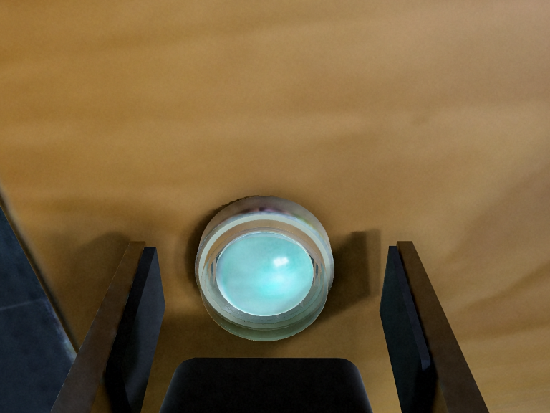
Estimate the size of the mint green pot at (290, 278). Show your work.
Real size ~ 3.4 cm
Edge pixels: (200, 280), (327, 280)
Apparent size = 327 - 200 = 127 px
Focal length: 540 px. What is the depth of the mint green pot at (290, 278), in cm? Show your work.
Depth = focal length * real size / apparent size = 540 * 3.4 / 127 = 14.5 cm
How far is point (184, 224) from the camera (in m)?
0.158
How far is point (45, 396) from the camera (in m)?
1.205
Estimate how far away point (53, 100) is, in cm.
14.3
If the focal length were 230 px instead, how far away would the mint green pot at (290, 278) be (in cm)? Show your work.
Depth = focal length * real size / apparent size = 230 * 3.4 / 127 = 6.2 cm
